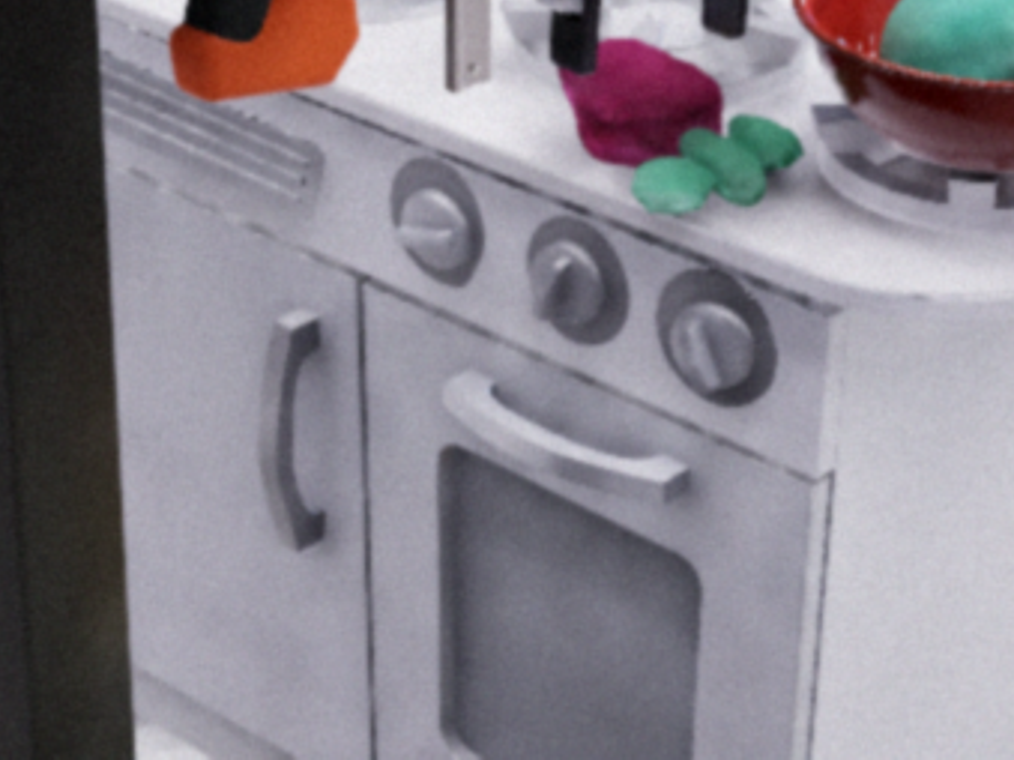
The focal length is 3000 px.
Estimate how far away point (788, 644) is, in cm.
123.8
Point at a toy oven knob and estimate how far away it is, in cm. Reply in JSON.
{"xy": [698, 351], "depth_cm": 119.6}
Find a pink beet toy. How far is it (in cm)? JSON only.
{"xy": [689, 160], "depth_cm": 119.7}
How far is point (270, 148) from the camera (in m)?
1.35
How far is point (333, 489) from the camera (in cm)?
142.0
